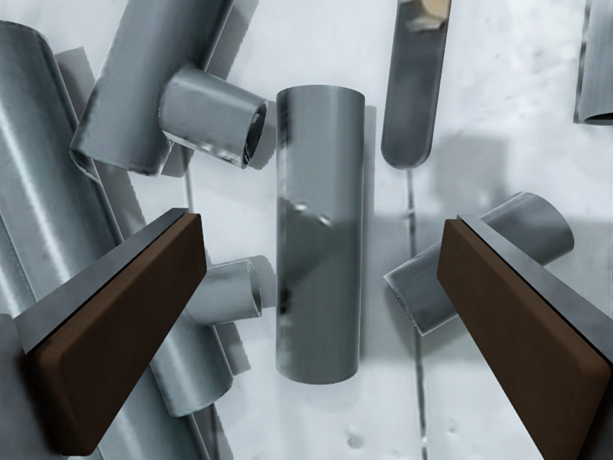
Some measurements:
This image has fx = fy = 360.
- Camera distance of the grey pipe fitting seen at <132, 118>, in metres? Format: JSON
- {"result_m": 0.126}
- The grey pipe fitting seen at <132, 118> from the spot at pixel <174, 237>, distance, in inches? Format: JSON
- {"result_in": 3.1}
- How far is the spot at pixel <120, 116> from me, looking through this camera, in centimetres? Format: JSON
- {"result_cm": 12.5}
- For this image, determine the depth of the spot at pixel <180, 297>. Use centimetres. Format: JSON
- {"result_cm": 7.0}
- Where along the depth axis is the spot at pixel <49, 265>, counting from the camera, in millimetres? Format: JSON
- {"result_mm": 128}
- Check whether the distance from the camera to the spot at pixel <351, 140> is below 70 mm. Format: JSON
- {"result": false}
